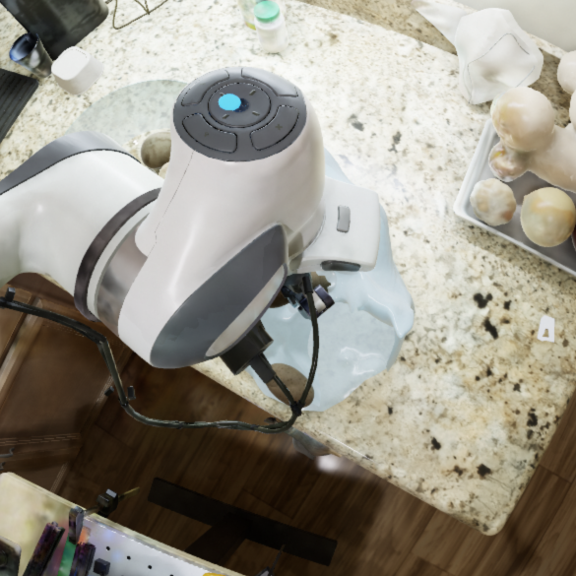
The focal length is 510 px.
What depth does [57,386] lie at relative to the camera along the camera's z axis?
3.960 feet

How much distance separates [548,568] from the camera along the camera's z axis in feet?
4.389

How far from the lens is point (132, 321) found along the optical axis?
0.266 metres

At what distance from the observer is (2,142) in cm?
83.5

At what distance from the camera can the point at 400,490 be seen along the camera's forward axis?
1.461m

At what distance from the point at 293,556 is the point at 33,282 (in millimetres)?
1134

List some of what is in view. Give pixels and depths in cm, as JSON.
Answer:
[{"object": "white plastic bag", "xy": [482, 32], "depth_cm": 62.1}]

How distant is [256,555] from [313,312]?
134.2cm

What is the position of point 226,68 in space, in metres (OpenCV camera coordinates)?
(-0.031, -0.122, 0.262)

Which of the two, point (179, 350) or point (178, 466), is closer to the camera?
point (179, 350)

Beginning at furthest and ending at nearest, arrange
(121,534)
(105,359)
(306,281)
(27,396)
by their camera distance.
(27,396) > (121,534) > (306,281) > (105,359)

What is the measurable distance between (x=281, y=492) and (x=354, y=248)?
1.304m

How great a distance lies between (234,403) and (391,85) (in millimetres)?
1123

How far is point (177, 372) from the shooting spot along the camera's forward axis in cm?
162.5

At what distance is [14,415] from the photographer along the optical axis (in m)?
1.067

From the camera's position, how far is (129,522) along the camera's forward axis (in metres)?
1.525

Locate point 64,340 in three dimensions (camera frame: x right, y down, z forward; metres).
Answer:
(-0.543, 0.122, 1.150)

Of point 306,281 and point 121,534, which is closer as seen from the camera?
point 306,281
